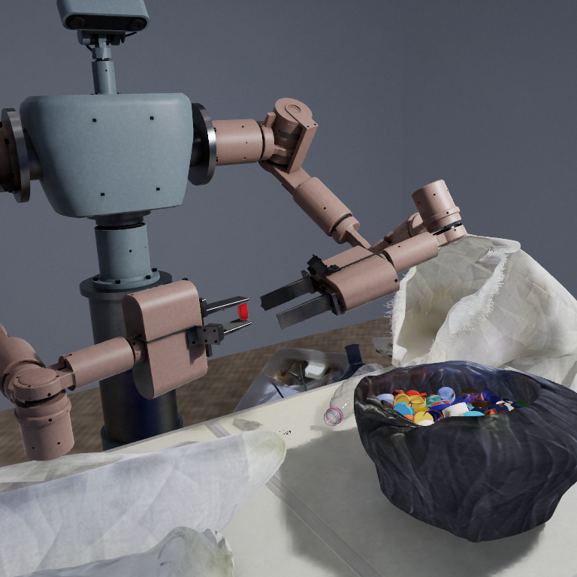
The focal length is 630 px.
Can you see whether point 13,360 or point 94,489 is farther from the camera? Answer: It would be point 13,360.
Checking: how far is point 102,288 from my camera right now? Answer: Roughly 48.8 in.
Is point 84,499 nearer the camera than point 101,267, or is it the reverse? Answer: point 84,499
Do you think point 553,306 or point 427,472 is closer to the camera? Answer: That's point 427,472.
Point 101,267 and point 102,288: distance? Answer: Straight line: 1.7 in.
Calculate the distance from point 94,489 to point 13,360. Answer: Best guess: 10.2 in.
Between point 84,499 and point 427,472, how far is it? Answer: Roughly 15.4 in in a straight line.
